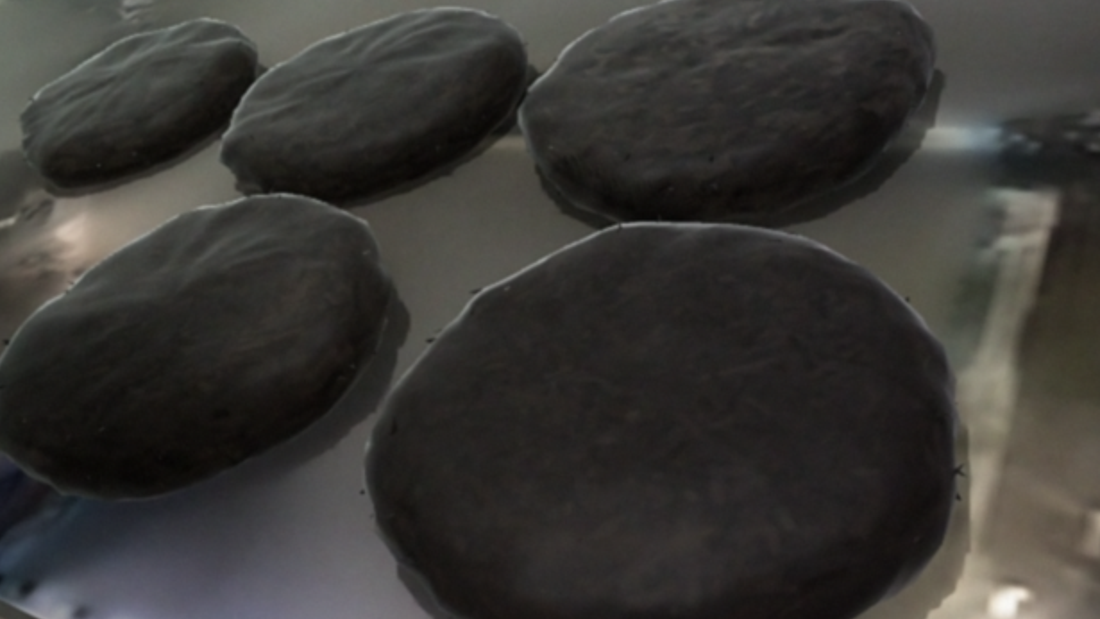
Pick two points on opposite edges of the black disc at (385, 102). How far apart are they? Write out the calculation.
Physical size ≈ 20.6 cm
Edge pixels: (223, 164), (527, 49)
Apparent size = √((527 - 223)² + (164 - 49)²) = 325 px
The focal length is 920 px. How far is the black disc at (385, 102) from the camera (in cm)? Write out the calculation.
Depth = focal length × physical size / apparent size = 920 × 20.6 / 325 = 58.3 cm
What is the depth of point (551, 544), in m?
0.283
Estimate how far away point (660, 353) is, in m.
0.330
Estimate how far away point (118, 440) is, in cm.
38.7
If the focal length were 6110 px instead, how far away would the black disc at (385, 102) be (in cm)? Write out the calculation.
Depth = focal length × physical size / apparent size = 6110 × 20.6 / 325 = 387.3 cm
